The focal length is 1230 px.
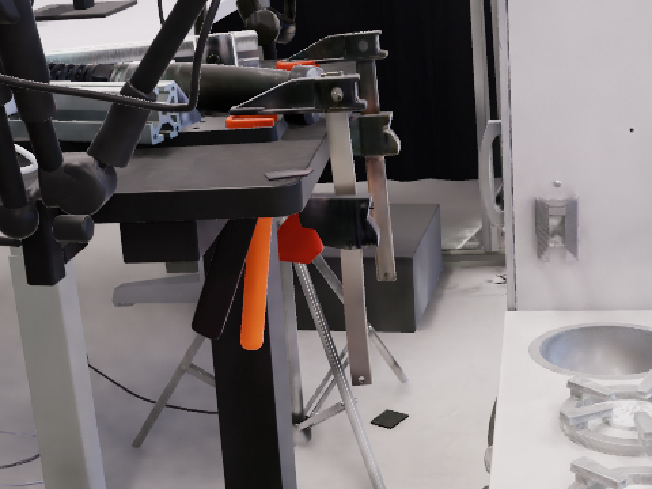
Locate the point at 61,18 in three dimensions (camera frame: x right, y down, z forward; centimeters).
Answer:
(-46.2, -39.6, 214.6)

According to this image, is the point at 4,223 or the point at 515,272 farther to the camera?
the point at 515,272

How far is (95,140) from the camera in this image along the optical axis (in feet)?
2.538

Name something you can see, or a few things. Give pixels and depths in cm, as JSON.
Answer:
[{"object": "toy sink", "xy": [580, 342], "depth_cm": 136.7}, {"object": "light stand", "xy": [292, 345], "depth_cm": 207.3}, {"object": "black tile", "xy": [394, 417], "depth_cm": 218.6}]

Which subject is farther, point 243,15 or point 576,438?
point 243,15

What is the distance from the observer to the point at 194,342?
206.8 cm

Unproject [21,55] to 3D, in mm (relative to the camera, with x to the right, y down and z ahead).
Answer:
(-177, -110, 711)

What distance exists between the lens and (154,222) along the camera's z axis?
83.7 cm

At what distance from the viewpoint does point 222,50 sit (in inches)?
46.32

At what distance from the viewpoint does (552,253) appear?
4.608 ft

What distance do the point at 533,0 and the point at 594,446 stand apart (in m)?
0.508

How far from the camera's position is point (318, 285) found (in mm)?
2605

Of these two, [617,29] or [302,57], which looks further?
[617,29]

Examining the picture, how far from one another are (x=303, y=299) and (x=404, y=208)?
1.389 feet

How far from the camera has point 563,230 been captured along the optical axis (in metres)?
1.390

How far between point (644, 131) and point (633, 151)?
0.083 ft

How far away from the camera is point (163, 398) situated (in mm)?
2089

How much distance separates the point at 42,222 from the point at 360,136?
0.469 m
